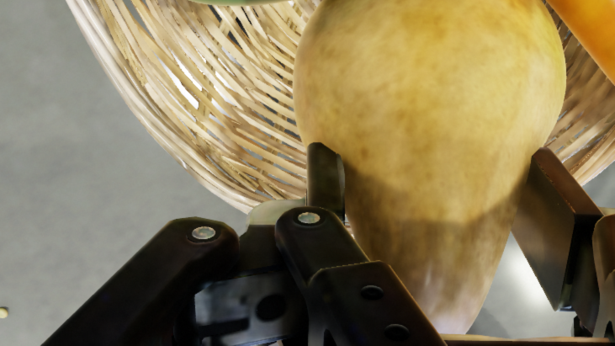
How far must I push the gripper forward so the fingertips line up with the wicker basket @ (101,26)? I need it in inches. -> Around 0.7 inches
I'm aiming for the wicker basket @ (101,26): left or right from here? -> Left
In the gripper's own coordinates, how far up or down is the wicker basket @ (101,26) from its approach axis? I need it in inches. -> 1.3 inches up
